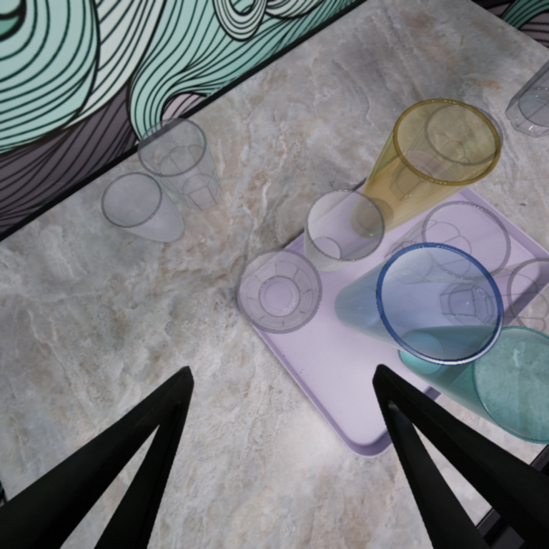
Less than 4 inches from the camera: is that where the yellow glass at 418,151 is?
no

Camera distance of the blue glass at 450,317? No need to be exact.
around 6 inches

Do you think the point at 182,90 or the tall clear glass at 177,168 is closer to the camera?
the tall clear glass at 177,168

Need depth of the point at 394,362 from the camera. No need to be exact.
around 10 inches

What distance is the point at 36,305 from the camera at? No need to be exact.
around 11 inches

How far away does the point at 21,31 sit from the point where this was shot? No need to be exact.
around 8 inches

